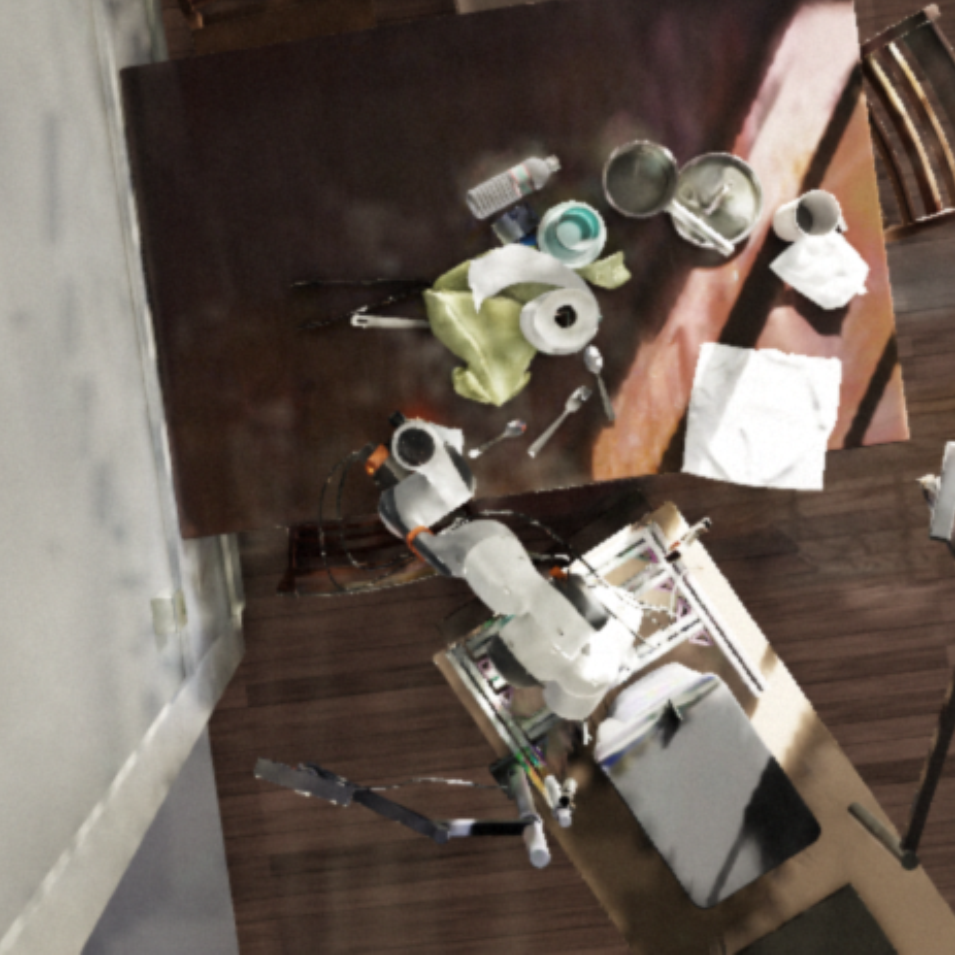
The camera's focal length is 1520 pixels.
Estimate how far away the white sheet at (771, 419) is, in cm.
308.2
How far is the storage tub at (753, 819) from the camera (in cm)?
295.0
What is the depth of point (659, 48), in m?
3.10
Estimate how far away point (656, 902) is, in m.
3.19
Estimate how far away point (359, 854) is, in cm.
400.4
